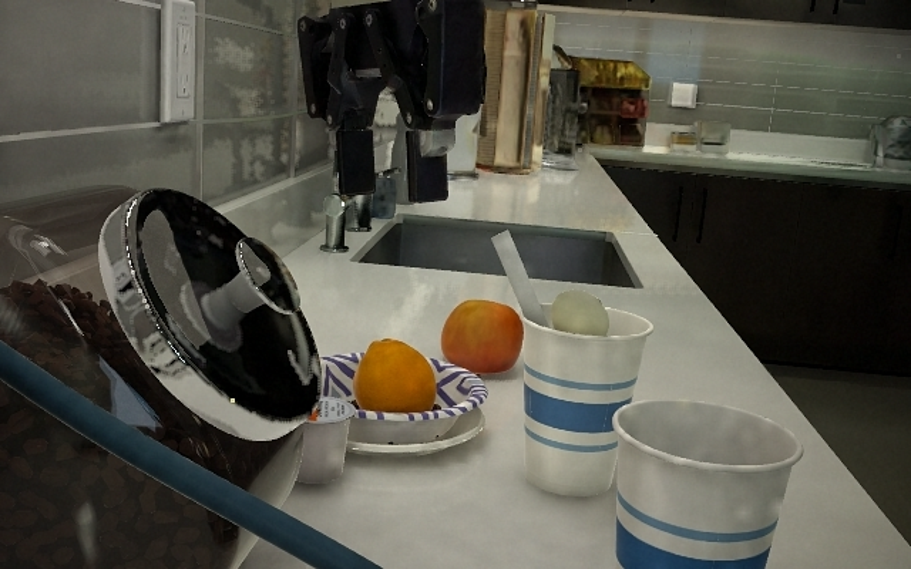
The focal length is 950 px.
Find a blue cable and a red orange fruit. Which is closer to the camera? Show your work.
Blue cable: at (164, 467), depth ≈ 24.5 cm
Red orange fruit: at (496, 347), depth ≈ 84.6 cm
Depths: 24.5 < 84.6
Closer: blue cable
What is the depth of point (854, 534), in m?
0.60
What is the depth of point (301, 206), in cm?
139.5
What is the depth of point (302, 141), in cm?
143.0
